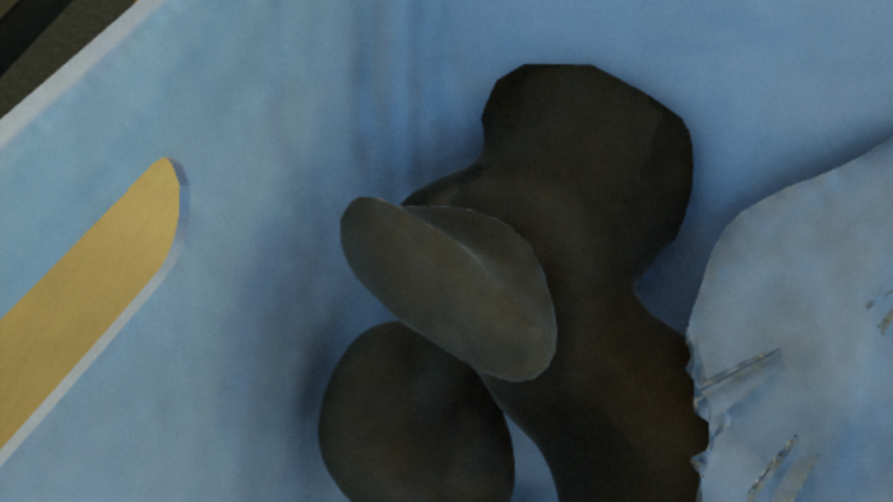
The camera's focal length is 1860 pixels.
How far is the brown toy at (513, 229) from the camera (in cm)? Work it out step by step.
Real size ≈ 8.9 cm
Endpoints: (513, 71), (513, 487)
Size in the image = 487 - 71 = 416 px
Distance from the camera = focal length × real size / size in the image = 1860 × 8.9 / 416 = 39.8 cm
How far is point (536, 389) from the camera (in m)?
0.38
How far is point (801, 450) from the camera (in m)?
0.36
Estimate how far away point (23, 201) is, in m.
0.28
